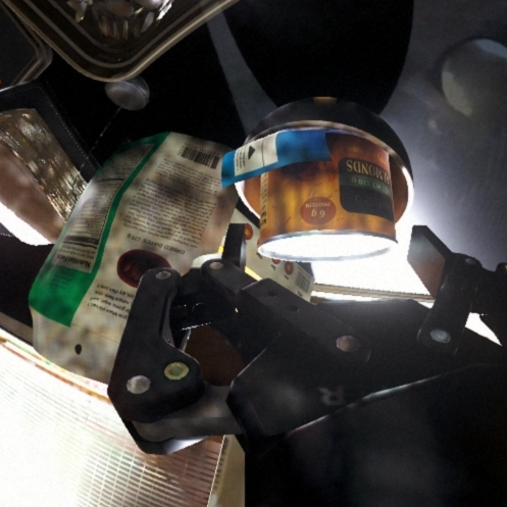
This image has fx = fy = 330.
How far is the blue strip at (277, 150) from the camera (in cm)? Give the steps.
True span ≈ 1.7 cm
Endpoints: (273, 133), (281, 166)
Apparent span = √((281 − 273)² + (166 − 133)²) = 34 px
Depth = focal length × true span ÷ apparent span = 330 × 1.7 ÷ 34 = 16.5 cm
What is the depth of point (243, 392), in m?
0.071
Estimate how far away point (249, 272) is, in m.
0.363
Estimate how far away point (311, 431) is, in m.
0.045
